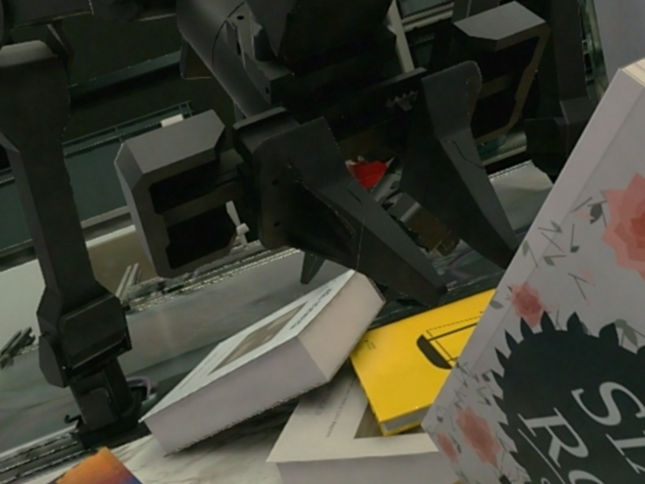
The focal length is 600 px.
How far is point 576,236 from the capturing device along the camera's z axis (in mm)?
150

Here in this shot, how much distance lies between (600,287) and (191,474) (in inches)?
17.79

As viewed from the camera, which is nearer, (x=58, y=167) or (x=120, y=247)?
(x=58, y=167)

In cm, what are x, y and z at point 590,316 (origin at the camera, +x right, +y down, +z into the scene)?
(6.6, 1.8, 15.6)

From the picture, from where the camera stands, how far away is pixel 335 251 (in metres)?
0.23

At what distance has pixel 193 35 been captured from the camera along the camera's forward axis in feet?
0.95

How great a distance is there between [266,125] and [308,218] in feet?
0.13

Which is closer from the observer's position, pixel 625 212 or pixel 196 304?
pixel 625 212

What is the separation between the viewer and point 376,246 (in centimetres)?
21.1

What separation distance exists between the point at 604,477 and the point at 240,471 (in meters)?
0.38

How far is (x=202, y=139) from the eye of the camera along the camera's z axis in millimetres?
205

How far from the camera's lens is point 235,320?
88.5cm

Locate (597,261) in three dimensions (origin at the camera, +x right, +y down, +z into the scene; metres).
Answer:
(0.064, 0.005, 0.147)

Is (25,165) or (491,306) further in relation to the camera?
(25,165)

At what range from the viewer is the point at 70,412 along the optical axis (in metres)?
0.74

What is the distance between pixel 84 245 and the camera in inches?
22.75

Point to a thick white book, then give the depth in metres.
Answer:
(330, 329), 0.498 metres

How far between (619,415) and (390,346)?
35.0 centimetres
